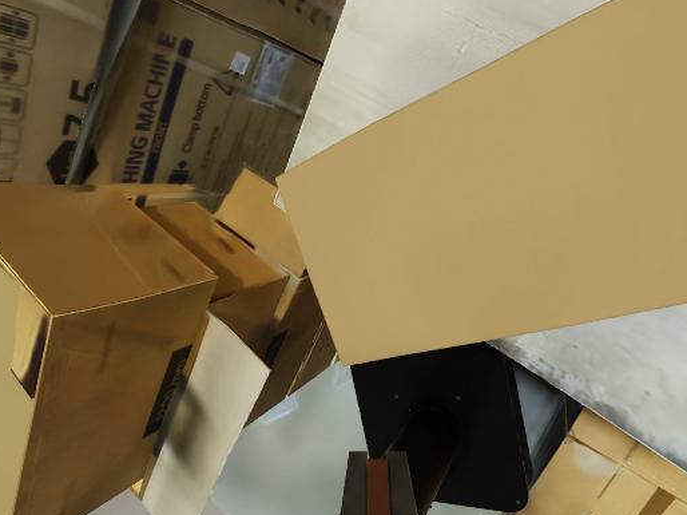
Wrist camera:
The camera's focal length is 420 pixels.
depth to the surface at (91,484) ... 31 in
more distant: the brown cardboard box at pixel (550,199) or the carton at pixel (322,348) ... the carton
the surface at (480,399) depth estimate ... 45 in
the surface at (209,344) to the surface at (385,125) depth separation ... 10 in
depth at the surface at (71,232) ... 26 in
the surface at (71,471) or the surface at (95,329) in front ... the surface at (95,329)
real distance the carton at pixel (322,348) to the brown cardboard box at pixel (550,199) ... 42 in
